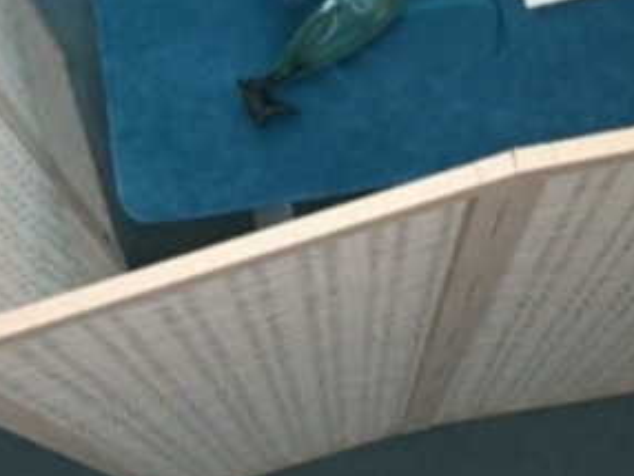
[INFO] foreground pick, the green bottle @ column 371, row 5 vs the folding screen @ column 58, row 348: folding screen
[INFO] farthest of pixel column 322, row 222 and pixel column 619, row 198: pixel column 619, row 198
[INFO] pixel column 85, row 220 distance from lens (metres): 2.39
